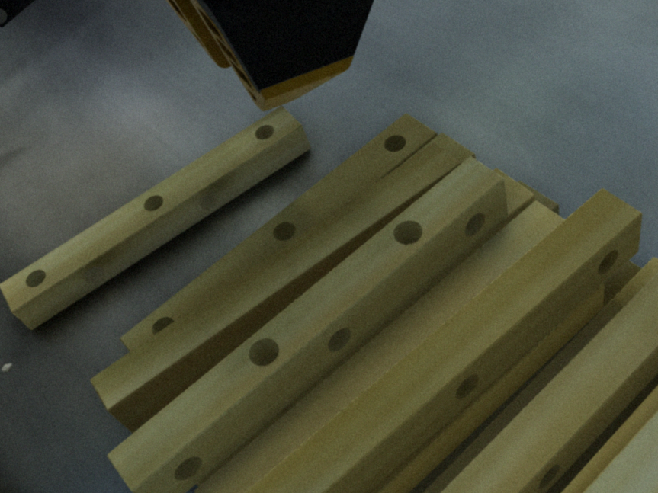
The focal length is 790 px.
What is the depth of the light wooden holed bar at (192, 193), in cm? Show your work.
Real size: about 13.3 cm
Opposite edges: (10, 310), (301, 125)
Size in pixels = sqrt((301 - 10)^2 + (310 - 125)^2) = 345 px
Distance from the camera = focal length * real size / size in pixels = 790 * 13.3 / 345 = 30.5 cm
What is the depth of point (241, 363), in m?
0.222
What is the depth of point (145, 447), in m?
0.213
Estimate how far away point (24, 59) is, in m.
0.413
